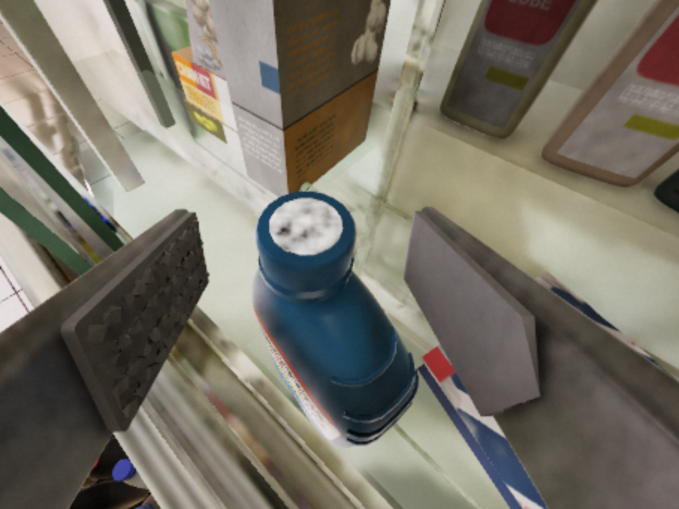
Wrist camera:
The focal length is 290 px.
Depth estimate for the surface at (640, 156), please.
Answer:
0.344m
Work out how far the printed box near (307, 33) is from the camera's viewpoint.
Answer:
0.263m
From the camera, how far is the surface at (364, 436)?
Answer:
0.131m
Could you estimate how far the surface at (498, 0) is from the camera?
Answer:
0.322m
